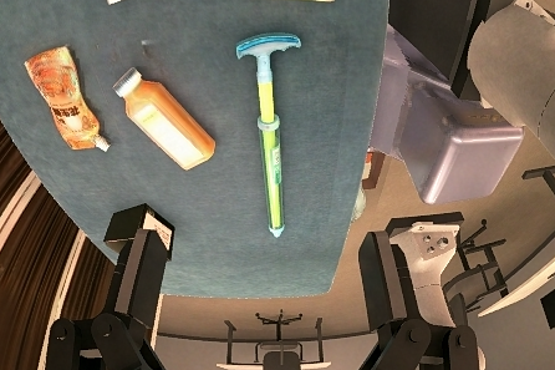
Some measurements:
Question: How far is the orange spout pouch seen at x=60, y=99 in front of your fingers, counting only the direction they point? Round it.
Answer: around 24 cm

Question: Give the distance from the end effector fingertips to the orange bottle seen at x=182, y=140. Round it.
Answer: around 29 cm

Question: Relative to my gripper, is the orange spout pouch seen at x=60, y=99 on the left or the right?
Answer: left

